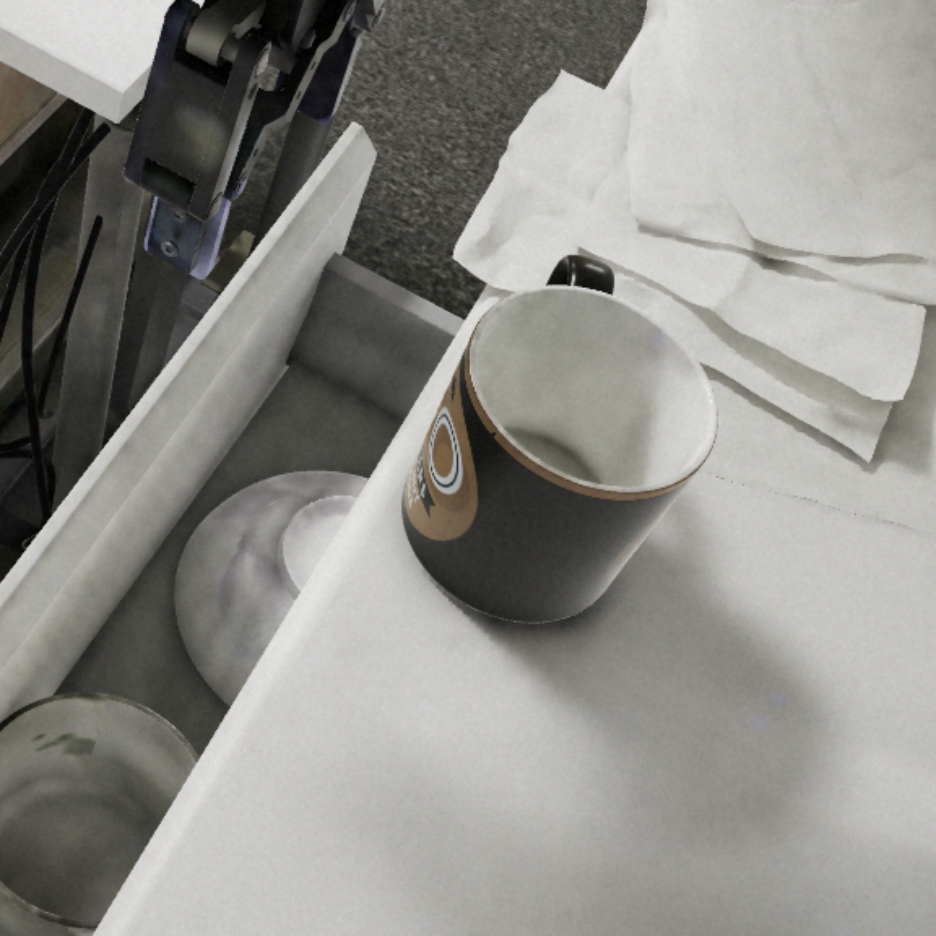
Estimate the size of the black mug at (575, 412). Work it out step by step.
True size ~ 12.4 cm
Opposite edges: (440, 586), (651, 315)
Size in pixels = sqrt((651 - 440)**2 + (586 - 315)**2) = 343 px
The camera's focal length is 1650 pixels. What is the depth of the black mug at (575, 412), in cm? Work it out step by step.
Depth = focal length * true size / size in pixels = 1650 * 12.4 / 343 = 59.7 cm
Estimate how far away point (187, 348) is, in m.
0.733
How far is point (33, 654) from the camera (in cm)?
67.8
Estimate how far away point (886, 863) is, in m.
0.585
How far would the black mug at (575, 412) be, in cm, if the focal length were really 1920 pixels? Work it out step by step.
Depth = focal length * true size / size in pixels = 1920 * 12.4 / 343 = 69.4 cm
